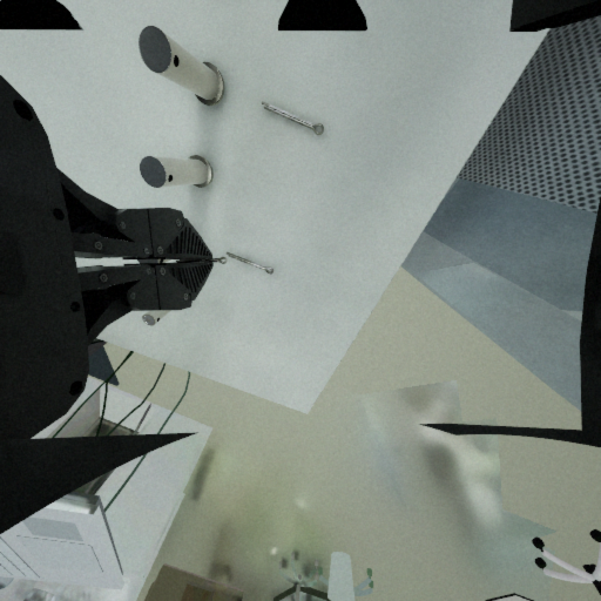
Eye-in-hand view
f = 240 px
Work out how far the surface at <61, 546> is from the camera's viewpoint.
Seen from the camera, the surface at <61, 546> lies at a depth of 28.9 cm.
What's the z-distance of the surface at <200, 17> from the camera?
From where the picture was taken, the surface at <200, 17> is about 17.4 cm away.
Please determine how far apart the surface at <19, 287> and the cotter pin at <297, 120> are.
From the surface at <19, 287> to the cotter pin at <297, 120> it is 20.5 cm.
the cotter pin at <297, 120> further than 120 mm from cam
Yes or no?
yes
